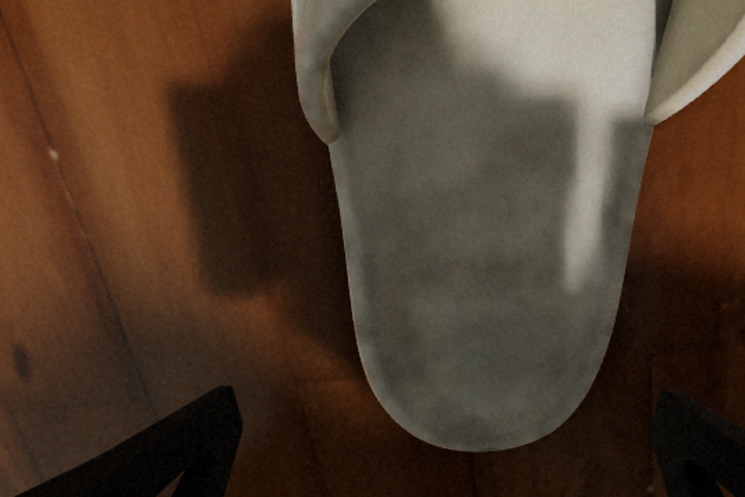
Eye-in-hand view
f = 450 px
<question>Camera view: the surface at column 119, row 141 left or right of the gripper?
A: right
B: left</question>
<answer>B</answer>
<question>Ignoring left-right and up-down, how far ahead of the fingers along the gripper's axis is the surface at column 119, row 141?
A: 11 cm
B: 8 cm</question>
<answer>B</answer>
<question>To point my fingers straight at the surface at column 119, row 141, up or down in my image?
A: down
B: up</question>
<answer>B</answer>
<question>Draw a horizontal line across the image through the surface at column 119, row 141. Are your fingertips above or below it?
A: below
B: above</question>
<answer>A</answer>
